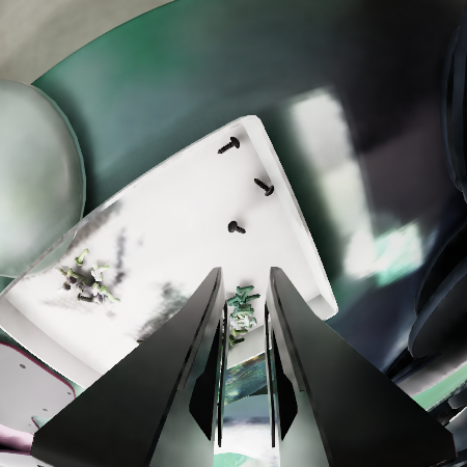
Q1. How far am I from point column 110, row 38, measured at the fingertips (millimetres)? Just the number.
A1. 107

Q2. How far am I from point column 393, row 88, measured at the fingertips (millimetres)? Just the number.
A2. 116

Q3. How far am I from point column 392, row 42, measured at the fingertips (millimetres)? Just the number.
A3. 132

